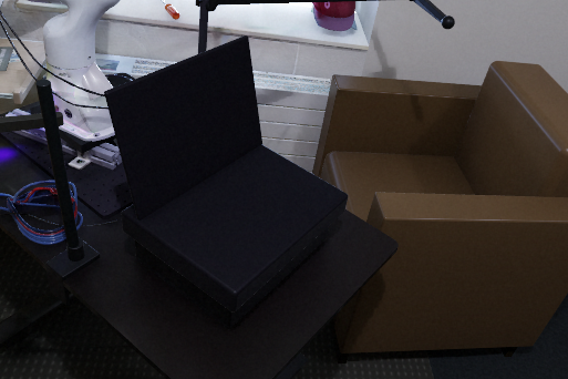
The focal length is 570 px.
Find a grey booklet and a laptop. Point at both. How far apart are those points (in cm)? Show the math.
Grey booklet: pixel (2, 54), depth ~ 178.3 cm
Laptop: pixel (186, 218), depth ~ 109.7 cm
Gap in the image plane ~ 86.1 cm
Depth gap = 178.3 - 109.7 = 68.6 cm
Total distance = sqrt(gap in the image plane**2 + depth gap**2) = sqrt(86.1**2 + 68.6**2) = 110.1 cm
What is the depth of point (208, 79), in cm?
114.8
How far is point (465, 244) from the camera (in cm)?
158.2
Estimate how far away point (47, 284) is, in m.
1.96
